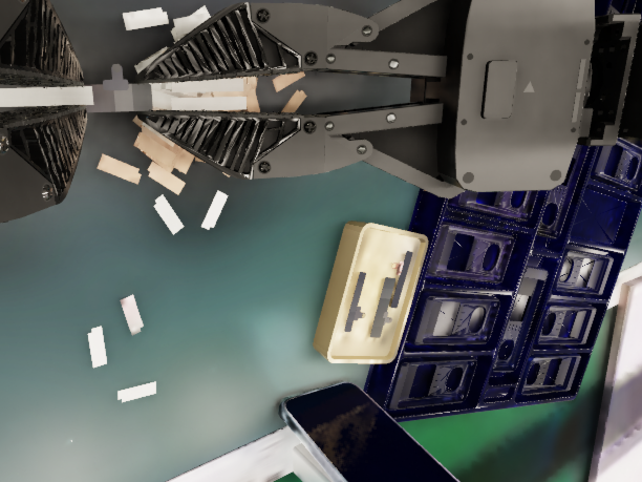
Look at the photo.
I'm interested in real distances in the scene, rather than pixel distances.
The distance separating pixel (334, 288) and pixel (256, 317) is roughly 0.060 m.
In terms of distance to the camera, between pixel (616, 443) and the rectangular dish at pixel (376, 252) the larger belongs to pixel (616, 443).
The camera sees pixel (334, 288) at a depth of 0.355 m.
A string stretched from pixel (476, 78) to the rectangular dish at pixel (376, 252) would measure 0.178 m.
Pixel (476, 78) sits 0.201 m from the camera.
